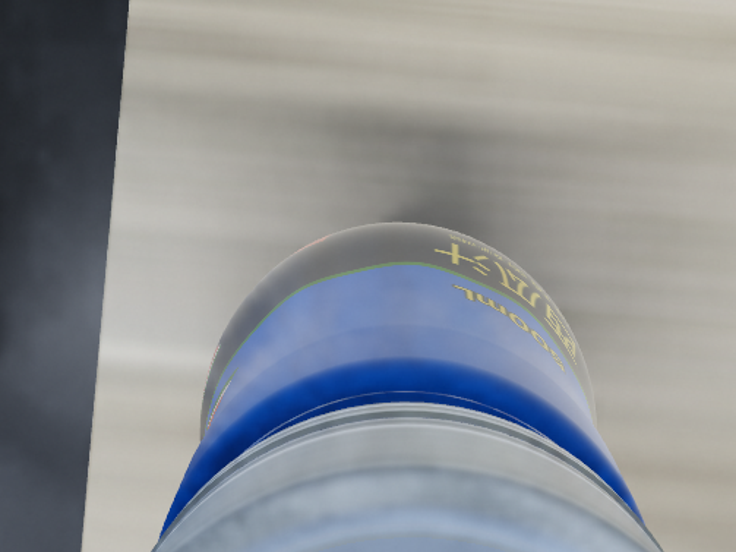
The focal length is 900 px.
The depth at the blue drink bottle located at (416,305) is 10.7 cm.
The camera sees the point at (72,401) at a depth of 75.4 cm.
Given the point at (531,341) and the point at (329,394), the farther one from the lens is the point at (531,341).
The point at (204,451) is at a depth of 8.1 cm.
